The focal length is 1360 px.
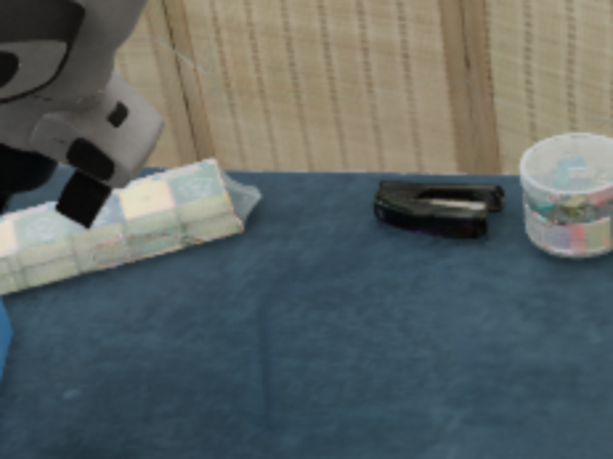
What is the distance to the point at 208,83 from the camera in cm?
200.5

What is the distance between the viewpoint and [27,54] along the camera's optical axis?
719 millimetres

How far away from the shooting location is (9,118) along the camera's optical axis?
2.650 ft

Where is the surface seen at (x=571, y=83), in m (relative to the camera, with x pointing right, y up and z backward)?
(0.318, 0.175, -1.628)

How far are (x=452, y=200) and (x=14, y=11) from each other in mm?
674

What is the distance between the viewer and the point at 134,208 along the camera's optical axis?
131.8 centimetres

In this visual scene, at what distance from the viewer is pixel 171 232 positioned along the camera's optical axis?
1319mm

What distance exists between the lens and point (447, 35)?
172.1 centimetres

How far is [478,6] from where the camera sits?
5.454 ft

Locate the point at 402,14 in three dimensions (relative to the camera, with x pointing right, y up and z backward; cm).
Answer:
(12.4, 27.8, -174.6)

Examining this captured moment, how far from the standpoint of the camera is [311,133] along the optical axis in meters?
1.953

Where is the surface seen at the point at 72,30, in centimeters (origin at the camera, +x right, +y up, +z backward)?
(-12.8, 10.9, -73.4)

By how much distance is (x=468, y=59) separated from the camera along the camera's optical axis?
1.725 meters
